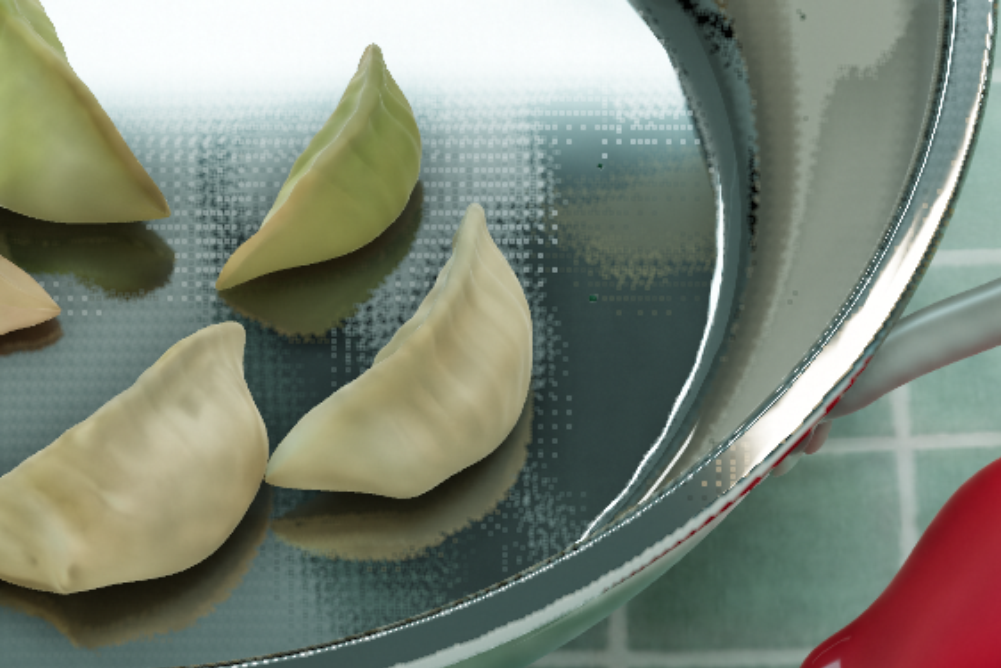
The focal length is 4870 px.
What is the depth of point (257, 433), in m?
0.775
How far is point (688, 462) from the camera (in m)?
0.785
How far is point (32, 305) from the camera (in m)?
0.798
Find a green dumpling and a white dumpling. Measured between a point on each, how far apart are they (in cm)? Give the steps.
Green dumpling: at (380, 180), depth ≈ 80.3 cm
White dumpling: at (458, 410), depth ≈ 77.4 cm
Difference in the image plane ≈ 4.1 cm
Depth difference = 80.3 - 77.4 = 2.9 cm
Distance = sqrt(difference in the image plane^2 + depth difference^2) = sqrt(4.1^2 + 2.9^2) = 5.0 cm
